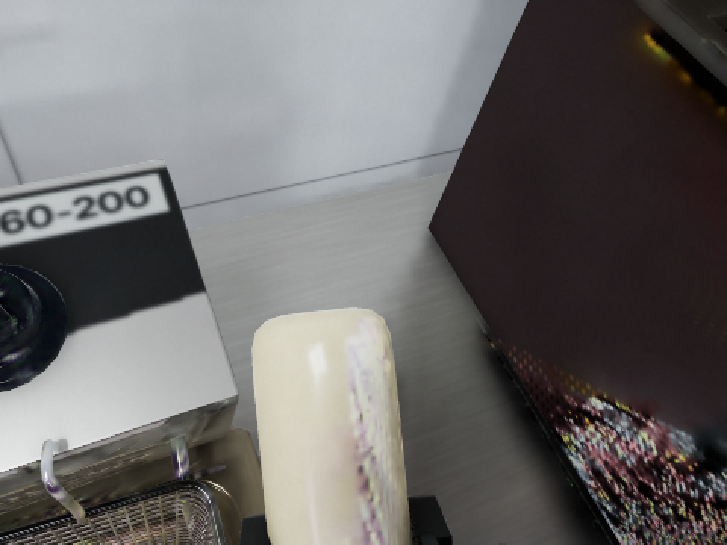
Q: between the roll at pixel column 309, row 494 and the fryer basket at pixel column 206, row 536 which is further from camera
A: fryer basket
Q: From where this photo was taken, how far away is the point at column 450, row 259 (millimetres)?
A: 622
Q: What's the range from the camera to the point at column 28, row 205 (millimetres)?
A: 267
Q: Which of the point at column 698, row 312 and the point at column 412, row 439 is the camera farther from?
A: point at column 412, row 439
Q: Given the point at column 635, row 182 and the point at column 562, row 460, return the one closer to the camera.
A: point at column 635, row 182
